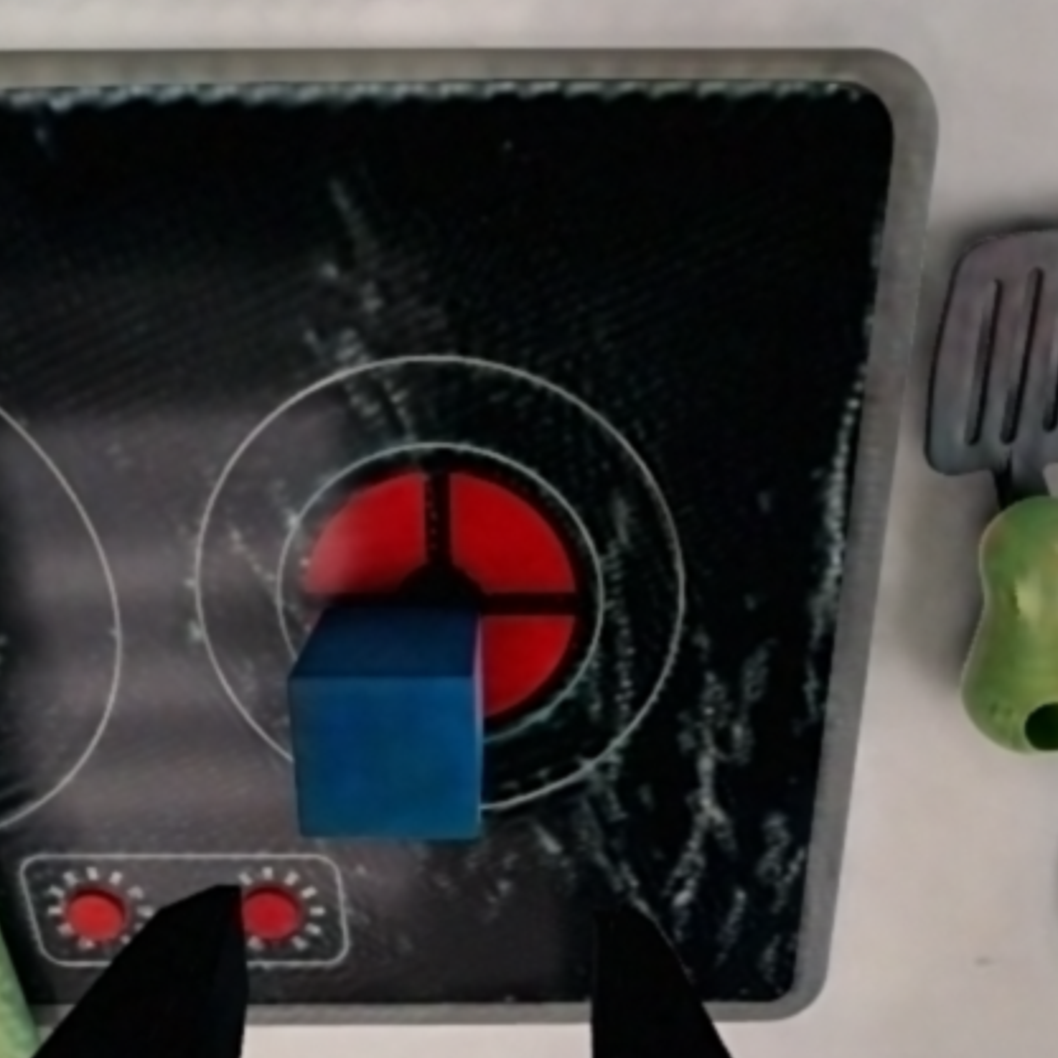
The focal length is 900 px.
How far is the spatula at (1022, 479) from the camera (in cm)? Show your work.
True size: about 8.7 cm
Edges: (991, 742), (1052, 231)
Size in the image = sqrt((1052 - 991)^2 + (742 - 231)^2) = 515 px
Depth = focal length * true size / size in the image = 900 * 8.7 / 515 = 15.2 cm
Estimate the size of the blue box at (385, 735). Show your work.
True size: about 4.1 cm
Edges: (385, 607), (385, 839)
Size in the image = 839 - 607 = 232 px
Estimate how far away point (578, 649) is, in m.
0.172
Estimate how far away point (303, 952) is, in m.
0.196
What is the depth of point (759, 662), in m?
0.172
